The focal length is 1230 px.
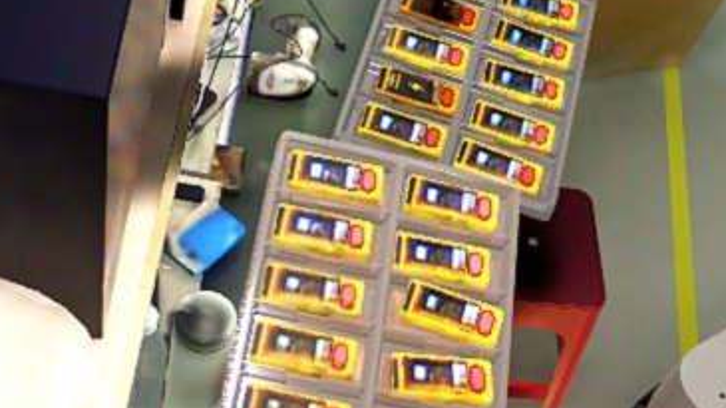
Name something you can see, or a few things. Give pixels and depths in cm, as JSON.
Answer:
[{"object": "clear tray", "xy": [355, 102], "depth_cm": 186.5}]

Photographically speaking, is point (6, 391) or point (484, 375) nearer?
point (6, 391)

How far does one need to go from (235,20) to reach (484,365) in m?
0.64

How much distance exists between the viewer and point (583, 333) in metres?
2.27

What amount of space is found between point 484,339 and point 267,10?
2.286 feet

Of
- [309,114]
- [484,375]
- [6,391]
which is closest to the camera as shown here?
[6,391]

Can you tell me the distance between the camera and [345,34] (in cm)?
197.1

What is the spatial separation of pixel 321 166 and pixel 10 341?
0.79m

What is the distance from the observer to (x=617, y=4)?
9.742 ft

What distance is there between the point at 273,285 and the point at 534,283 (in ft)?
2.58

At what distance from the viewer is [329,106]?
187.9 centimetres

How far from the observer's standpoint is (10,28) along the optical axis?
2.848 ft

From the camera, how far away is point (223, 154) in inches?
69.24

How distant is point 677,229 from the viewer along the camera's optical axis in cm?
293.0

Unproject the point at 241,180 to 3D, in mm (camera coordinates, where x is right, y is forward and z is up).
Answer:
(-172, 1742, 34)

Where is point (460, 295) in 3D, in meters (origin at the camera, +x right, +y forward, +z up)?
(0.127, 1.601, -0.120)

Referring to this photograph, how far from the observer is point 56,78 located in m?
0.85
